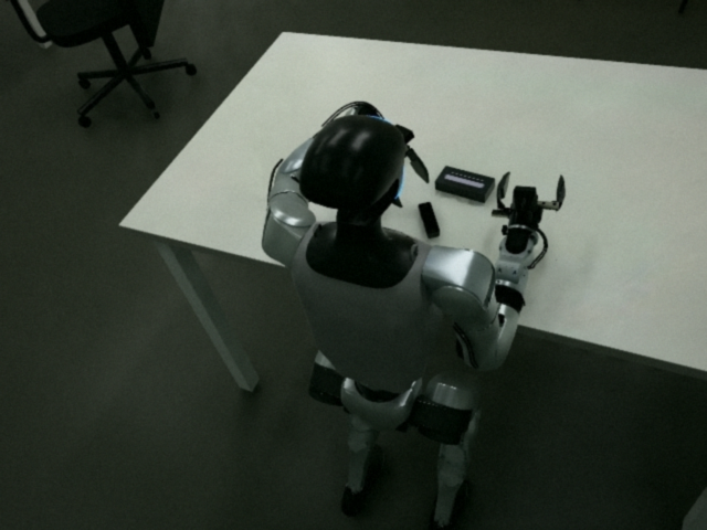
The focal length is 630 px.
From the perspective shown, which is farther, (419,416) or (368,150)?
(419,416)

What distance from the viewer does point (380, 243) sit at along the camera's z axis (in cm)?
83.8

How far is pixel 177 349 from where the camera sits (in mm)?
2144

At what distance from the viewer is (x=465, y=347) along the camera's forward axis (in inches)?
36.99

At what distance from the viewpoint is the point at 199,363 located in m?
2.091

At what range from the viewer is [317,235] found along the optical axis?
896 millimetres

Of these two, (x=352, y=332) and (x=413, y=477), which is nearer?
(x=352, y=332)

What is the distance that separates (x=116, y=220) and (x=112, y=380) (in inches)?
31.24

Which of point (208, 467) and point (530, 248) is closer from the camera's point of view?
point (530, 248)

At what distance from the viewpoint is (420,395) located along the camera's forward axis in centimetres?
118.6

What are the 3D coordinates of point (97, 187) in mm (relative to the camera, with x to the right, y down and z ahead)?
(-1129, -344, 2789)

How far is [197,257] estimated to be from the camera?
7.906 feet

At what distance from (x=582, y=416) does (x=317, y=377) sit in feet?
3.008

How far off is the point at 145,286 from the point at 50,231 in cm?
61.4

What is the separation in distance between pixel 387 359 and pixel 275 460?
39.79 inches

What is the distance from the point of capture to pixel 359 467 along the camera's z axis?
63.77 inches

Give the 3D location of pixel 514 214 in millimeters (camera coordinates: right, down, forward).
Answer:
(280, -88, 1102)

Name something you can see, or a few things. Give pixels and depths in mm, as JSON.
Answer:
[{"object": "black box lid", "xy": [478, 192], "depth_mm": 1267}]
